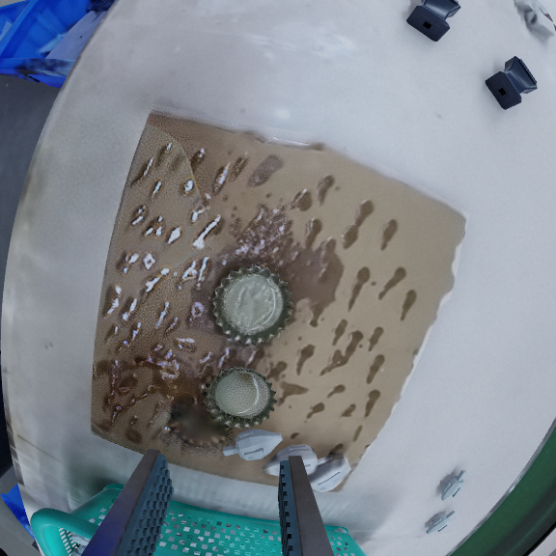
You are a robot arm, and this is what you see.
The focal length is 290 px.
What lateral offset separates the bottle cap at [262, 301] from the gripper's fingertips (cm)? right 1.4 cm
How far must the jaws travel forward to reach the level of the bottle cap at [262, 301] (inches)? approximately 1.2 in
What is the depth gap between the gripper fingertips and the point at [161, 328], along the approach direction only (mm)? approximately 35 mm
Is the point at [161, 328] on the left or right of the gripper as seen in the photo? left
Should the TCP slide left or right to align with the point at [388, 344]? right
